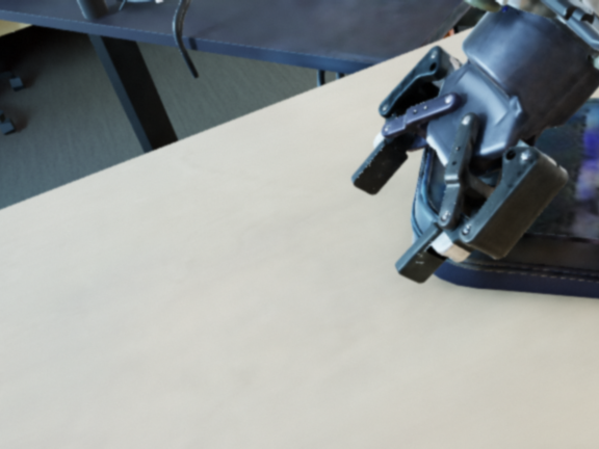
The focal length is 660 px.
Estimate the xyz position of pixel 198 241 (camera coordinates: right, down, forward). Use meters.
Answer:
(-0.077, 0.013, 0.499)

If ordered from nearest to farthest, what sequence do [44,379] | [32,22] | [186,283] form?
1. [44,379]
2. [186,283]
3. [32,22]

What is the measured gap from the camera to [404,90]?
0.436 m

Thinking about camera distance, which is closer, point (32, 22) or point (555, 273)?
point (555, 273)

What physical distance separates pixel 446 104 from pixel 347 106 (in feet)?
0.703

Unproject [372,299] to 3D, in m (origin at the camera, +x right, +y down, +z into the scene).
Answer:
(0.047, 0.048, 0.418)

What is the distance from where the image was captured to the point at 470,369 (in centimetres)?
36.5

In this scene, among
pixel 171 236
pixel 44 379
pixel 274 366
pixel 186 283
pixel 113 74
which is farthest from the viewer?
pixel 113 74

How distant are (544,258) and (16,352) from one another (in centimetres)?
35.0

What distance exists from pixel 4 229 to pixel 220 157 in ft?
0.636

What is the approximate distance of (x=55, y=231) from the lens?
549 millimetres

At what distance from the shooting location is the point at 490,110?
0.365 m

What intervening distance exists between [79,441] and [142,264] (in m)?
0.144

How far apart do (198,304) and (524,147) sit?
0.237m

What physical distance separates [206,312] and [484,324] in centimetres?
18.0

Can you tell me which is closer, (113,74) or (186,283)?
(186,283)

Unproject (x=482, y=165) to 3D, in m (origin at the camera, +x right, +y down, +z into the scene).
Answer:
(0.103, -0.033, 0.370)

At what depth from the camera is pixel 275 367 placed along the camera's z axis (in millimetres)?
396

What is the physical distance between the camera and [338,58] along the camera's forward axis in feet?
2.230

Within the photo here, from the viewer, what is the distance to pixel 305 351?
1.310 ft

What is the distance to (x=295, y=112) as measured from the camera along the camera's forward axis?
605 millimetres

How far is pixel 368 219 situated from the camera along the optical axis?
0.475m

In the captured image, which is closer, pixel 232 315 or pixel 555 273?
pixel 555 273
